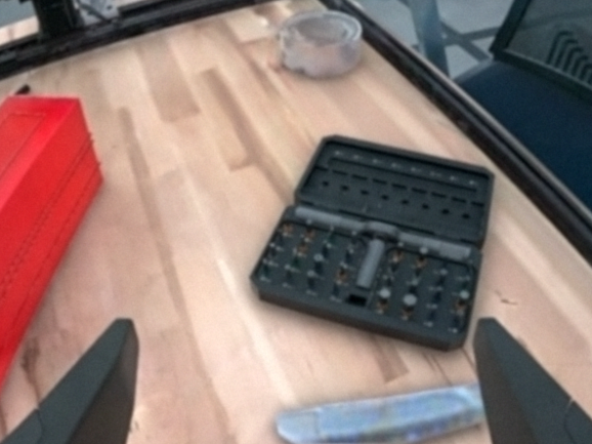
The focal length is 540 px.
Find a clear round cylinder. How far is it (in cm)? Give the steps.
Position in the image: (314, 34)
Endpoints: (280, 43), (360, 43)
Span in pixels = 360 - 280 = 80 px
Real span ≈ 9.2 cm
Depth = focal length · real span / span in pixels = 540 · 9.2 / 80 = 62.1 cm
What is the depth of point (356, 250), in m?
0.403
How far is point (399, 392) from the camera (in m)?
0.335
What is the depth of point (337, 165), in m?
0.482
